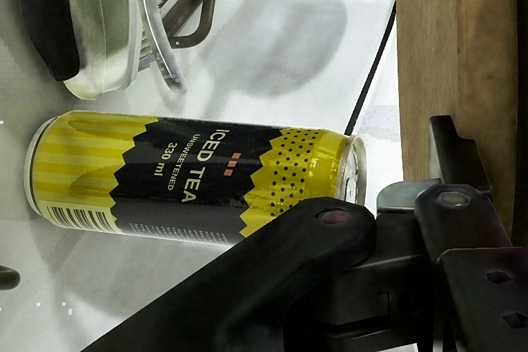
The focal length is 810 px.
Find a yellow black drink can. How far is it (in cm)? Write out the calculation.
Location: (74, 190)
Edges: (24, 168), (365, 193)
Size in the image = √((365 − 24)² + (193 − 168)²) = 342 px
Physical size ≈ 15.5 cm
Distance from the camera = focal length × physical size / size in the image = 810 × 15.5 / 342 = 36.7 cm
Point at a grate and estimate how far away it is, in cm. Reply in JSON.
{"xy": [186, 42], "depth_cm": 46.7}
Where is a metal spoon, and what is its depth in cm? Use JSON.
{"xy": [156, 38], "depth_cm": 27.5}
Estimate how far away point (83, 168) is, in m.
0.36
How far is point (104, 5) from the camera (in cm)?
37.2
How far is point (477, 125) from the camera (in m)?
0.15
